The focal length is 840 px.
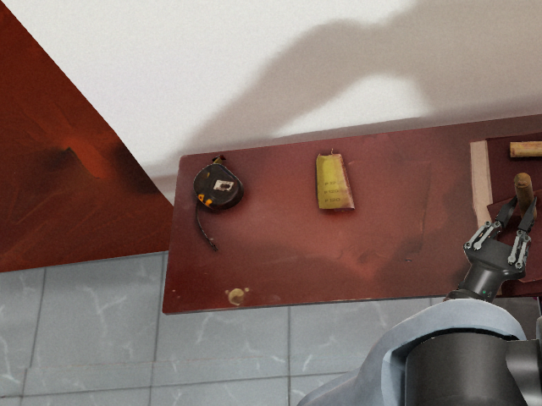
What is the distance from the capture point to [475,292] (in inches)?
45.23

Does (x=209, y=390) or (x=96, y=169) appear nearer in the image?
(x=96, y=169)

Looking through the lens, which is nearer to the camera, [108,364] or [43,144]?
[43,144]

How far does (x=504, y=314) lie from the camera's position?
26.92 inches

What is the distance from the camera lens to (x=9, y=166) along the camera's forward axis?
1771mm

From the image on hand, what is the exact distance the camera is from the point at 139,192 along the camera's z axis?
1900 millimetres

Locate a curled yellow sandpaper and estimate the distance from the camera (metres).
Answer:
(328,177), 1.381 metres

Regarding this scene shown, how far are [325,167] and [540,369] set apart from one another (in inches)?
30.77

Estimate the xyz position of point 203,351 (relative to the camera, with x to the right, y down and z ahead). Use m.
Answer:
(-0.166, 0.368, 2.072)

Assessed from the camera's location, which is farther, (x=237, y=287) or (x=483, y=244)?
(x=237, y=287)

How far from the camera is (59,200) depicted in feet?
6.32

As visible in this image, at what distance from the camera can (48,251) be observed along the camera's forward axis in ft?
7.21

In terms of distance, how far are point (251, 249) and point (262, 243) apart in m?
0.02

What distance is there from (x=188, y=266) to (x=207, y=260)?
3.5cm

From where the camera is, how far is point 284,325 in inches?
80.55

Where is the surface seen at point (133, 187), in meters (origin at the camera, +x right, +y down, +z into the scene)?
(-0.308, -0.035, 1.876)

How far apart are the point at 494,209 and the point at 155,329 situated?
1.10 metres

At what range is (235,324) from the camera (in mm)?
2080
